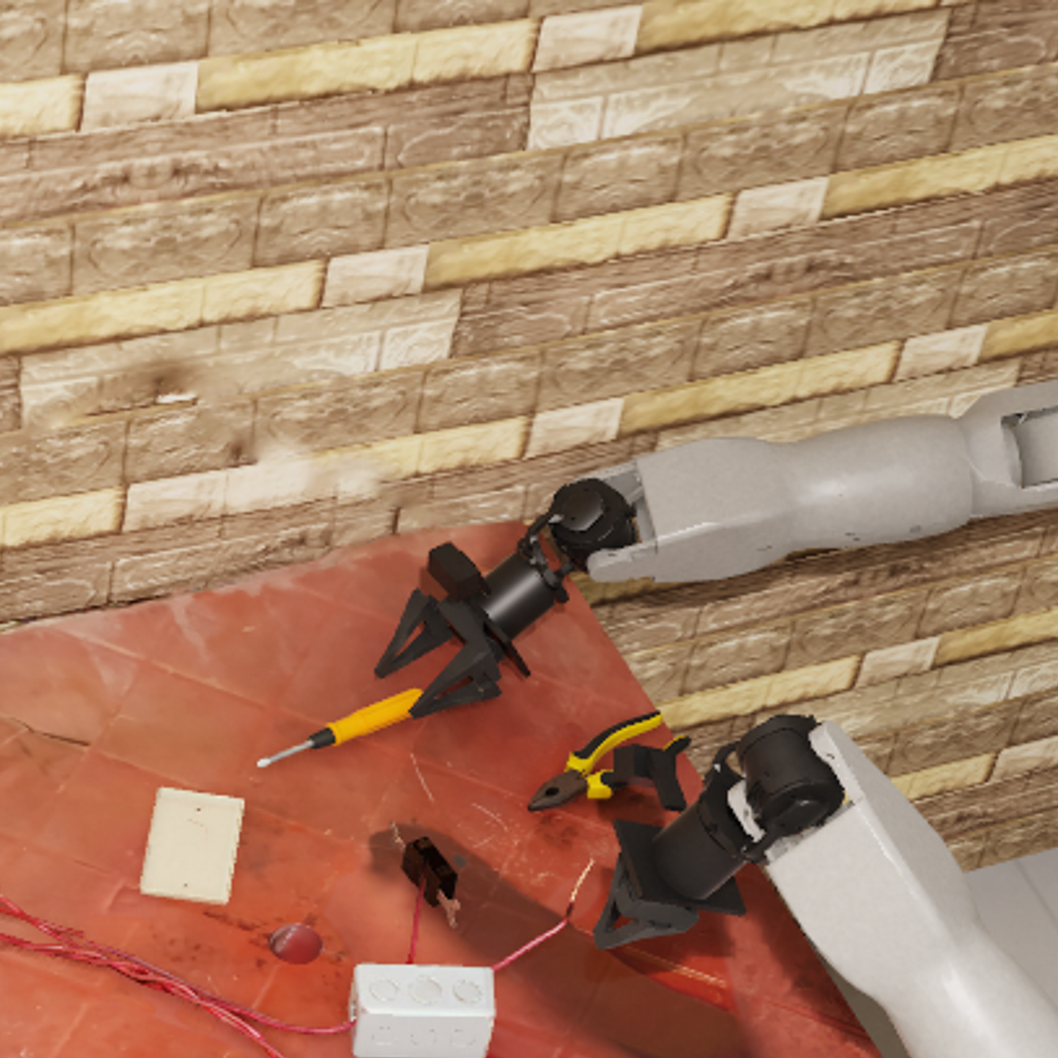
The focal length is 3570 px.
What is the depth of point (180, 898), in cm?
285.3
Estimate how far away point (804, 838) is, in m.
2.523
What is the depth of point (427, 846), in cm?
288.7
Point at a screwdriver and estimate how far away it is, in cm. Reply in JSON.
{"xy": [386, 713], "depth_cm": 300.3}
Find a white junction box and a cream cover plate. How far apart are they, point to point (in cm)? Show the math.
White junction box: at (440, 1007), depth ≈ 273.5 cm
Cream cover plate: at (167, 846), depth ≈ 288.8 cm
Difference across the image ≈ 25.4 cm
Depth difference = 288.8 - 273.5 = 15.3 cm
Total distance = sqrt(difference across the image^2 + depth difference^2) = sqrt(25.4^2 + 15.3^2) = 29.7 cm
